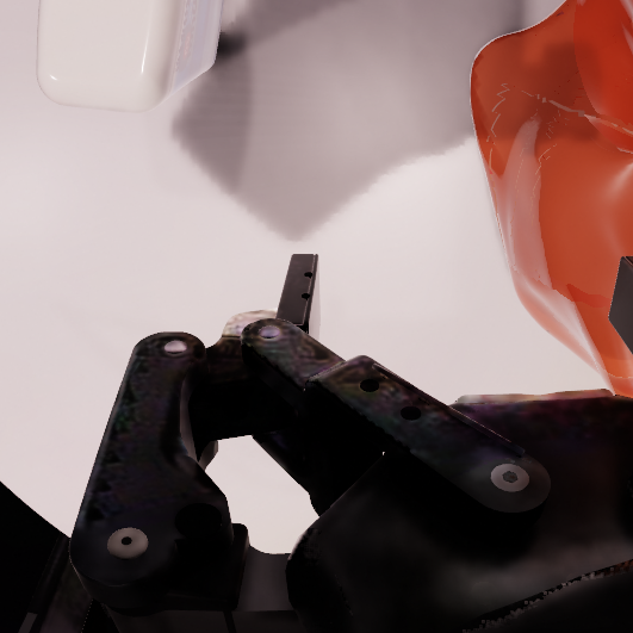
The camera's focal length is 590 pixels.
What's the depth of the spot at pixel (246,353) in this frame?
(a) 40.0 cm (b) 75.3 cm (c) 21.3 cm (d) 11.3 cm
d
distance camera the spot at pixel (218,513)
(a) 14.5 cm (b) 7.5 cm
b
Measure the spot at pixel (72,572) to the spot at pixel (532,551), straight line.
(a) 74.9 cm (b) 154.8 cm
b
